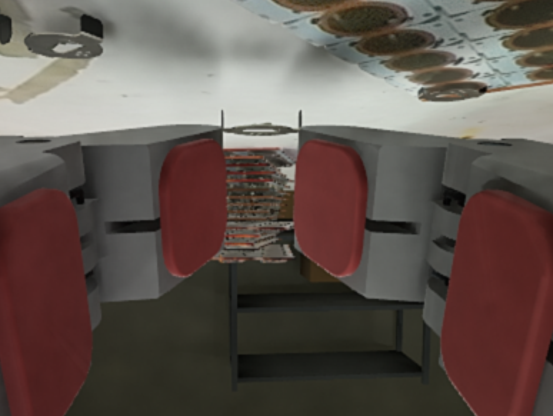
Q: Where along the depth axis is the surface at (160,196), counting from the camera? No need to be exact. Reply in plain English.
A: I'd estimate 10 centimetres.
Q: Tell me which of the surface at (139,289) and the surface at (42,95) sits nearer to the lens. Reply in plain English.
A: The surface at (139,289), I think.
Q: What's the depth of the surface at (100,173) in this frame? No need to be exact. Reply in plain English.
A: The depth is 9 centimetres.
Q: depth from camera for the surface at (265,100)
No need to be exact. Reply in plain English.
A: That's 19 centimetres.
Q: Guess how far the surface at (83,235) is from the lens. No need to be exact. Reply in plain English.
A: It's about 9 centimetres away.
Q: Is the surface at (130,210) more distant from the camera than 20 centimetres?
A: no
